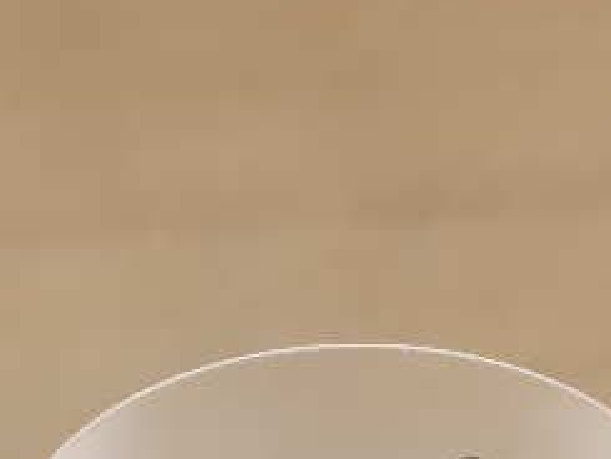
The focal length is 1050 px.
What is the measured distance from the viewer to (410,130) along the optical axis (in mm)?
410

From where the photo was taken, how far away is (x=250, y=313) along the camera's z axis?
431 millimetres

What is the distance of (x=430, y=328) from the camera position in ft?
1.45

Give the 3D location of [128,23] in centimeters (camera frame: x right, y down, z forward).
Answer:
(-6.5, -7.5, 38.5)

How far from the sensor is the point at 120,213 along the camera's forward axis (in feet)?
1.35

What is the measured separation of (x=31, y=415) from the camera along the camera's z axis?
17.22 inches

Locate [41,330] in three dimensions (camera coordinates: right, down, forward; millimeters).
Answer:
(-105, 40, 425)

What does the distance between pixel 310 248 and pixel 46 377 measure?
12.0 centimetres

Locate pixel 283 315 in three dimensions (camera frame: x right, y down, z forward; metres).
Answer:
(-0.009, 0.035, 0.433)

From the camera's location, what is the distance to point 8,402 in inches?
17.10

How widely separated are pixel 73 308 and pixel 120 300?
0.02 metres

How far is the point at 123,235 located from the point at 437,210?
4.95 inches

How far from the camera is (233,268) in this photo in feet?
1.39

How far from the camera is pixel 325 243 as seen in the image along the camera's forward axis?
42.3 cm

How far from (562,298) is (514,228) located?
40 millimetres

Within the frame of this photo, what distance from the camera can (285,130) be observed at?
1.330 feet
